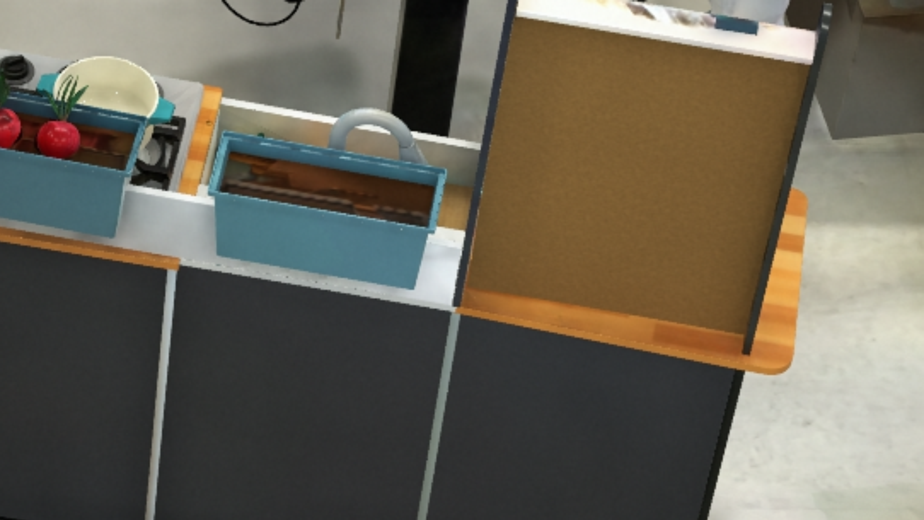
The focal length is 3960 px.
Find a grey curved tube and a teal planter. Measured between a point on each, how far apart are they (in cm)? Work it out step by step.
Grey curved tube: at (375, 115), depth ~ 449.4 cm
Teal planter: at (287, 181), depth ~ 451.2 cm
Difference across the image ~ 12.6 cm
Depth difference = 451.2 - 449.4 = 1.8 cm
Straight-line distance = sqrt(difference across the image**2 + depth difference**2) = sqrt(12.6**2 + 1.8**2) = 12.7 cm
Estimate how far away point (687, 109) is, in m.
4.366
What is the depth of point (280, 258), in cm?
453.9
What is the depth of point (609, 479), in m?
4.797
